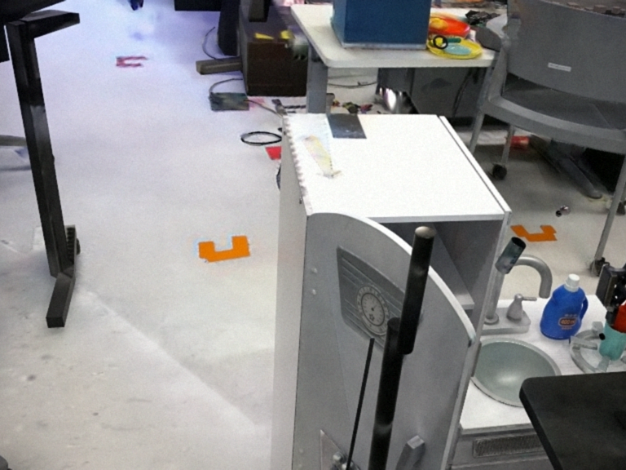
Prompt: Identify the one closer to the camera: pixel x=468, y=323 or the faucet spout at pixel x=542, y=290.
Response: pixel x=468, y=323

Prompt: Distance of pixel x=583, y=59 relative to pixel x=395, y=319?
Response: 165 cm

Prompt: What's the range from the camera to the teal cup at pixel x=618, y=341?
Response: 113 cm

Prompt: quick q: the blue detergent bottle at pixel x=558, y=320 farther from cam than pixel x=395, y=319?
Response: yes

Prompt: Would you say pixel x=328, y=261 sits under 40 cm away from the camera?
Response: no

Prompt: Depth of pixel x=455, y=443 from the viewer?
Response: 107 cm

Prompt: Guess how far pixel x=59, y=213 is from the lens.
Response: 188 cm

Prompt: How far does pixel x=601, y=146 lie from the point of view of this shot?
Response: 202 cm

